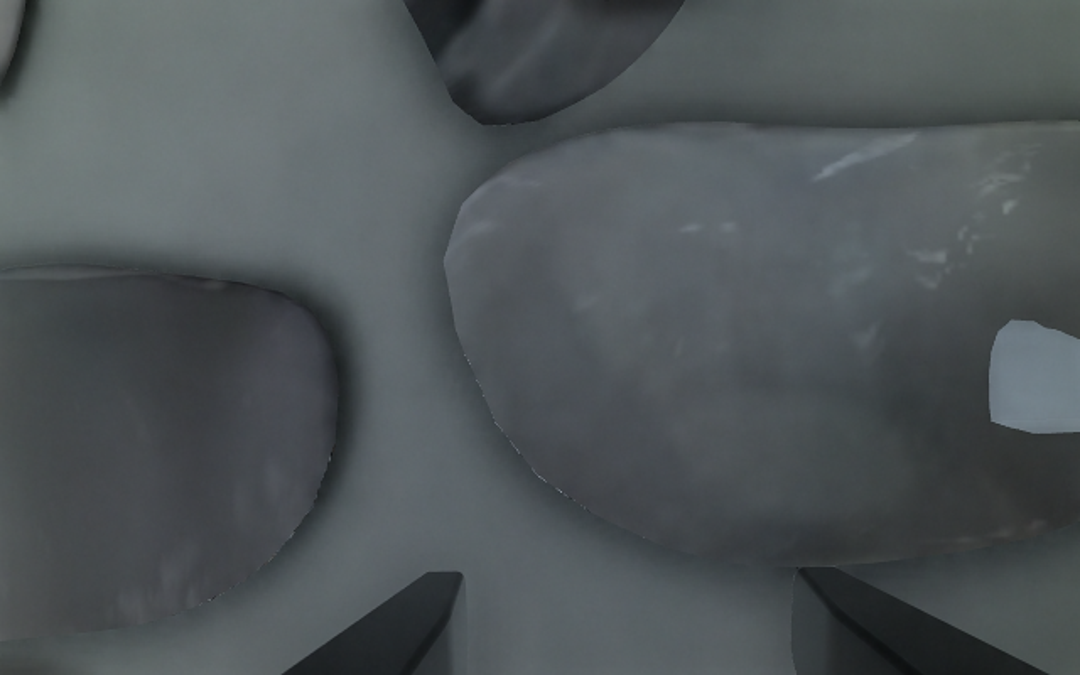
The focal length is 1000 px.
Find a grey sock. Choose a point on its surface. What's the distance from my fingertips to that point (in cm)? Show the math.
Where the fingertips would meet: at (628, 617), depth ≈ 10.7 cm
Grey sock: at (702, 378), depth ≈ 14.0 cm
Forward = object depth − fingertip depth = 14.0 − 10.7 = 3.3 cm
Right of the fingertips ≈ 1.3 cm
Down from the fingertips ≈ -2.4 cm
Distance = √(forward² + right² + down²) = √(3.3² + 1.3² + (-2.4)²) = 4.3 cm
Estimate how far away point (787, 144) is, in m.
0.138
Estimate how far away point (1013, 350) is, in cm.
13.9
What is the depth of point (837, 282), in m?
0.138
